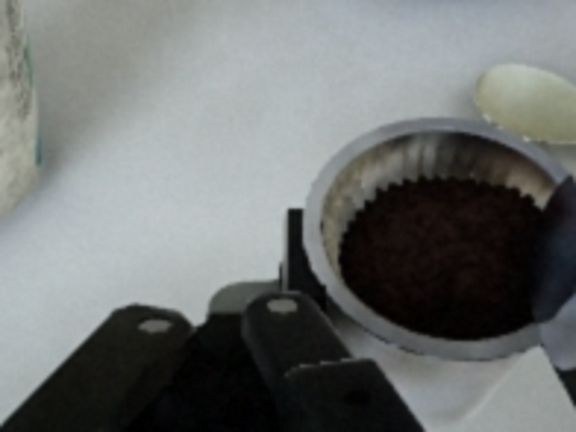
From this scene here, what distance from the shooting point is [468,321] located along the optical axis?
141 mm

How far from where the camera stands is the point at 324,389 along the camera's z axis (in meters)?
0.096

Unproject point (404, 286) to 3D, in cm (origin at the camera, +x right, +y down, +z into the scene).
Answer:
(2.0, 1.3, 14.9)

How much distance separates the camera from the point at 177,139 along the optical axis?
0.298 meters

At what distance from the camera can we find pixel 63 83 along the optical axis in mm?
314

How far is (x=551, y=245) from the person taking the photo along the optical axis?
0.463ft

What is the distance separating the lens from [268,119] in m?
0.305

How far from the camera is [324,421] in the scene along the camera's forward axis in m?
0.091

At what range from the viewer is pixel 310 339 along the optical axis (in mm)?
114
